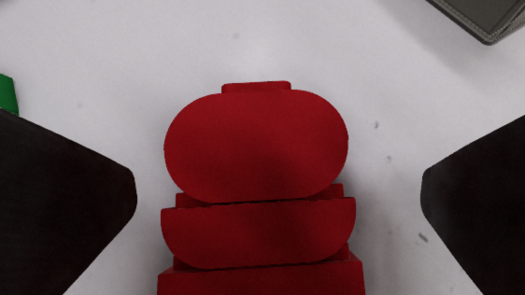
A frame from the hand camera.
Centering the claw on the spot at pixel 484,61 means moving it 0.10 m to the right and 0.02 m up.
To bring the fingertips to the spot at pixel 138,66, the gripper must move 0.07 m to the left, 0.02 m up and 0.07 m forward.
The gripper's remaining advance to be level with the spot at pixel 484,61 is 0.07 m.
